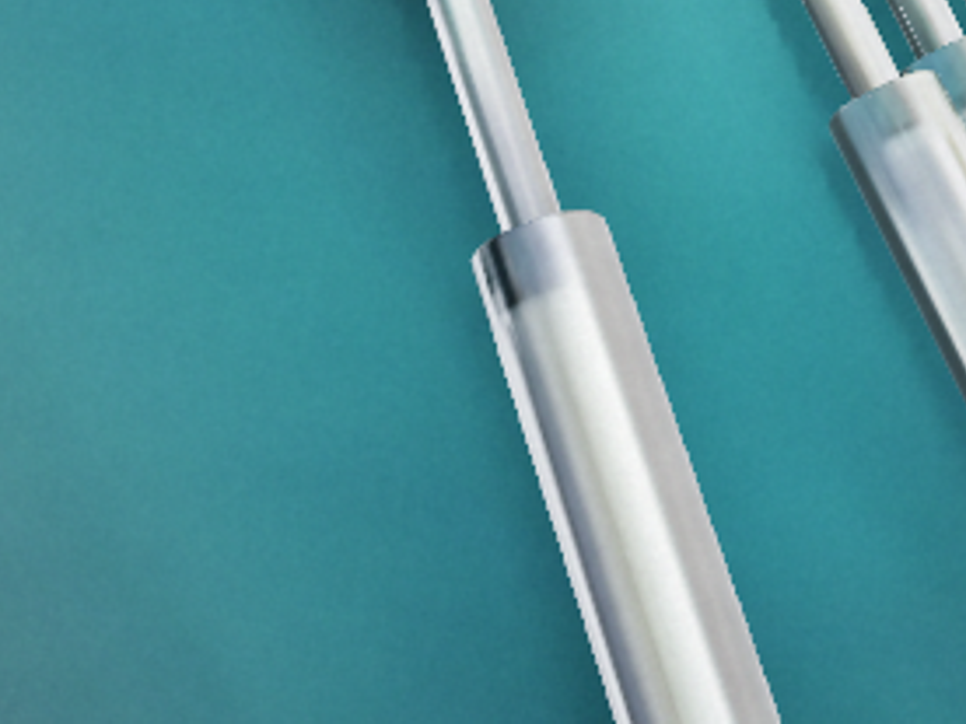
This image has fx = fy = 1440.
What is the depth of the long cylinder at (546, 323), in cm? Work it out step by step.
Physical size: about 1.5 cm
Edges: (497, 341), (629, 295)
Size in the image = sqrt((629 - 497)^2 + (341 - 295)^2) = 140 px
Depth = focal length * physical size / size in the image = 1440 * 1.5 / 140 = 15.4 cm
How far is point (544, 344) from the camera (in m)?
0.149
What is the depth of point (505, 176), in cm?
15.8
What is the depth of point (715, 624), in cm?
14.0
